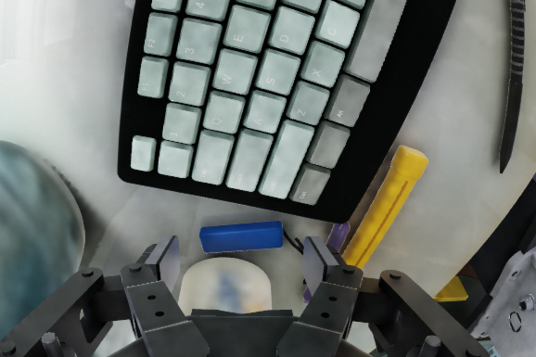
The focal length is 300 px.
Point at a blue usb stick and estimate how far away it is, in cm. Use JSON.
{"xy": [258, 240], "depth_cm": 17.1}
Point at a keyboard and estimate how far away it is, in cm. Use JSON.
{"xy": [246, 67], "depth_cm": 10.4}
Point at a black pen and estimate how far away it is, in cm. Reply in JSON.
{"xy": [514, 115], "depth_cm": 10.8}
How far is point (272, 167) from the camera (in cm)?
13.3
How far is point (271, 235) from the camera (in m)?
0.168
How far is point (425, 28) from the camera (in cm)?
9.1
